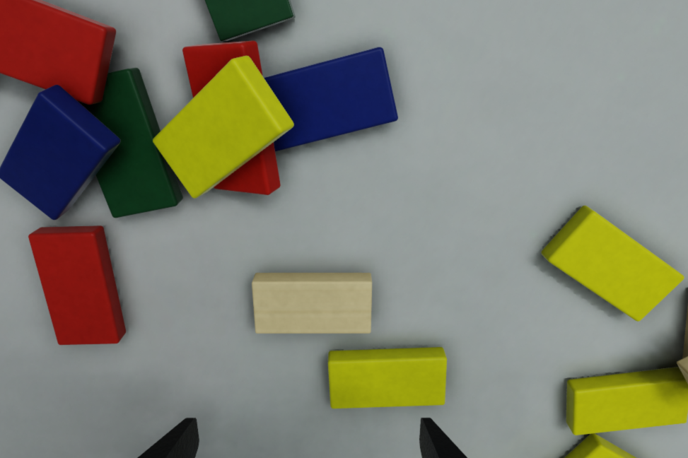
lateral and vertical fingertip move to the blue domino brick at 44,150 - 7.2cm left; 7.5cm up
TCP approach offset of the blue domino brick at 44,150 - 2.2cm
Image up/down needed from the gripper axis for the wooden domino brick at 317,292 - up
jaw alignment to the yellow domino brick at 223,125 - 2.1cm left; 8.3cm up
point 410,290 up/down from approach axis (gripper frame) - 2.1cm up
hand lateral shift for point 604,95 - 8.9cm right
claw alignment to point 51,339 - 9.7cm left; 0.1cm up
